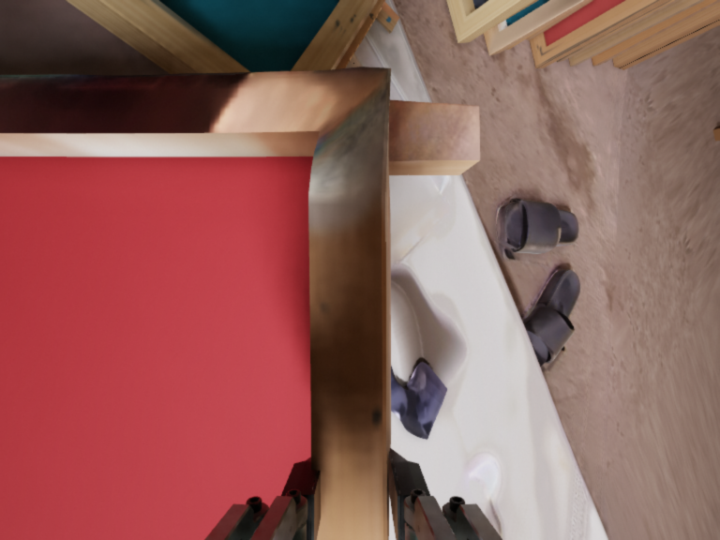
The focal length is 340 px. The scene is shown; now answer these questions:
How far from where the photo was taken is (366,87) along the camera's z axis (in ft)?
0.51

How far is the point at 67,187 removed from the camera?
0.20 metres

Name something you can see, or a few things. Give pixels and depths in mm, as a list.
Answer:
- dark grey slipper (537, 230): 710 mm
- dark blue-purple cloth (427, 388): 527 mm

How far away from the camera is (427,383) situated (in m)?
0.53

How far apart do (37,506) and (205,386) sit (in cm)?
12.8

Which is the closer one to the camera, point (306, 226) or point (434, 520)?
point (434, 520)

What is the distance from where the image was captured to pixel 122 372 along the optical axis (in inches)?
7.92

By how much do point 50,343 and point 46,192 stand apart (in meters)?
0.09

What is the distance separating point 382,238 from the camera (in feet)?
0.46

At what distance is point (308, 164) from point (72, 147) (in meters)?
0.13

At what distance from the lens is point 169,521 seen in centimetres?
20.0

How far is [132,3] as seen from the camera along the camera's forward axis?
0.29 meters

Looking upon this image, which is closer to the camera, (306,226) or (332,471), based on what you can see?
(332,471)

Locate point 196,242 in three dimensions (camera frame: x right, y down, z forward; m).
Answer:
(-0.096, -0.016, 0.199)

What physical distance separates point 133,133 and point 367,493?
0.20 m

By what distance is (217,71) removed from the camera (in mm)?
322

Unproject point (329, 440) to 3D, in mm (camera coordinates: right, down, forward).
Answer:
(-13, 72, 143)

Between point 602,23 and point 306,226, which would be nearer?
point 306,226
